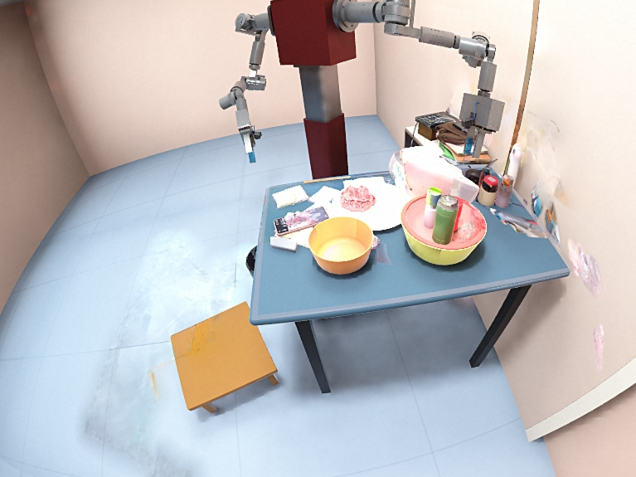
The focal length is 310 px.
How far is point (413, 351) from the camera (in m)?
1.400
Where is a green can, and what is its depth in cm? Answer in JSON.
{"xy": [445, 212], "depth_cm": 69.8}
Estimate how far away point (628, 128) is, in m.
0.455
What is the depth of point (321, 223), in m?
0.833
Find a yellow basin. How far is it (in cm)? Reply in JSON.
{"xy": [450, 257], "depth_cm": 73.8}
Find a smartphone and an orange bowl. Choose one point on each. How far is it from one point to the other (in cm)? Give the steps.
Smartphone: pixel (296, 225), depth ≈ 93.1 cm
Orange bowl: pixel (349, 240), depth ≈ 87.2 cm
Gap across the image ≈ 16.6 cm
Depth gap = 93.1 - 87.2 = 5.9 cm
Total distance = √(gap across the image² + depth gap²) = √(16.6² + 5.9²) = 17.6 cm
